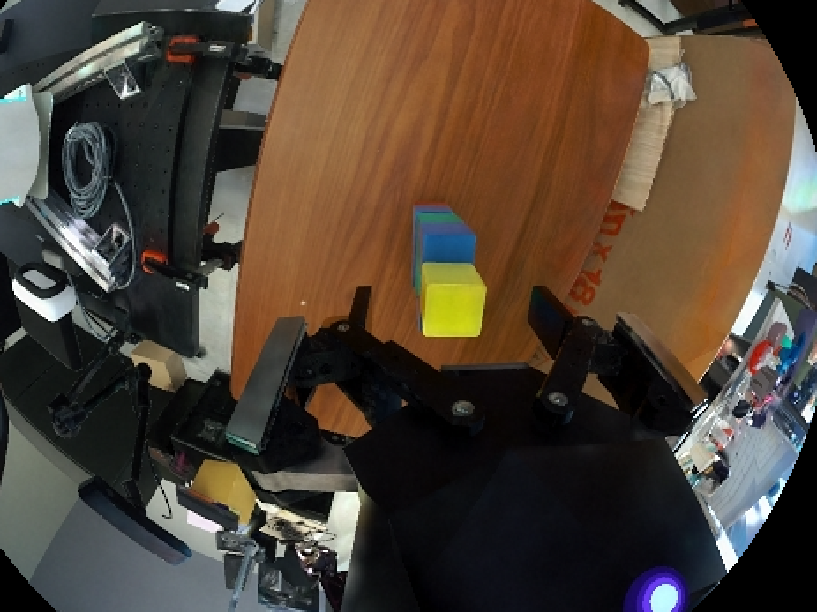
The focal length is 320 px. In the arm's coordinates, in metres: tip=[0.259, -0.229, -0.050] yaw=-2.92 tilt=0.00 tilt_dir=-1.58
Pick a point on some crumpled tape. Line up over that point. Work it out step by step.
Crumpled tape: at (673, 83)
Where the gripper would land: (448, 287)
Gap right in the picture ≈ 0.259 m
Gap up in the picture ≈ 0.181 m
Picture right, in the arm's axes = (cos(yaw), sin(yaw)) = (cos(-2.92), sin(-2.92)) = (-0.976, -0.220)
Picture up, in the arm's axes = (-sin(yaw), cos(yaw)) = (0.220, -0.976)
Move = gap right × picture right + gap up × picture up = 0.259 × (-0.976, -0.220) + 0.181 × (0.220, -0.976) = (-0.213, -0.234) m
Goal = tip + move = (0.259, -0.229) + (-0.213, -0.234) = (0.046, -0.463) m
Length of the move = √((-0.213)² + (-0.234)²) = 0.316 m
Lined up to begin with (within 0.02 m)? 0.316 ≥ 0.02, so no
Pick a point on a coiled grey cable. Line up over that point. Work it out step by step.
Coiled grey cable: at (104, 171)
Where the gripper would land: (448, 287)
Gap right in the picture ≈ -0.394 m
Gap up in the picture ≈ 0.095 m
Picture right, in the arm's axes = (cos(yaw), sin(yaw)) = (cos(-2.92), sin(-2.92)) = (-0.976, -0.220)
Picture up, in the arm's axes = (-sin(yaw), cos(yaw)) = (0.220, -0.976)
Move = gap right × picture right + gap up × picture up = -0.394 × (-0.976, -0.220) + 0.095 × (0.220, -0.976) = (0.405, -0.006) m
Goal = tip + move = (0.259, -0.229) + (0.405, -0.006) = (0.664, -0.235) m
Length of the move = √(0.405² + (-0.006)²) = 0.405 m
Lined up to begin with (within 0.02 m)? 0.405 ≥ 0.02, so no
